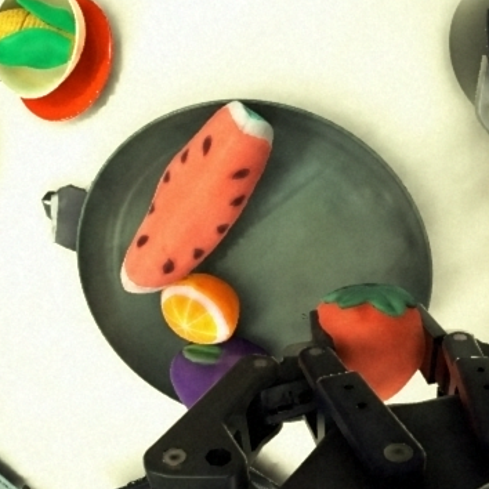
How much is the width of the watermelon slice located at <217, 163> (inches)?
2.0 inches

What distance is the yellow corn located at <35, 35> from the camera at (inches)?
7.1 inches

